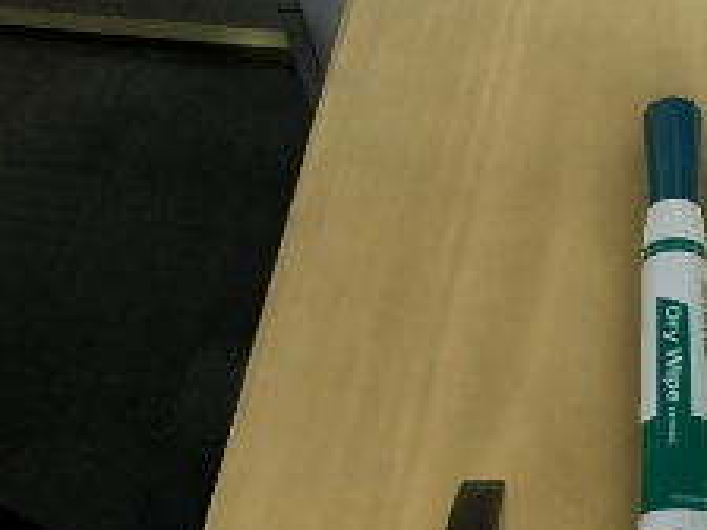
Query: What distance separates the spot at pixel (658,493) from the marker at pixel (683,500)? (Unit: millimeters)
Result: Roughly 6 millimeters in a straight line.
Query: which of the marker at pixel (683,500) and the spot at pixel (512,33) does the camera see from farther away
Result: My answer is the spot at pixel (512,33).
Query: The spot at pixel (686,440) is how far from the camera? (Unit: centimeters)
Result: Depth: 21.4 centimeters.
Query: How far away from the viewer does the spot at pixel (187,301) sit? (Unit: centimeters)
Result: Approximately 121.2 centimeters.
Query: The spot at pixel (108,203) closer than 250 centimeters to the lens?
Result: Yes
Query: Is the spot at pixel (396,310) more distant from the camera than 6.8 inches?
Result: Yes
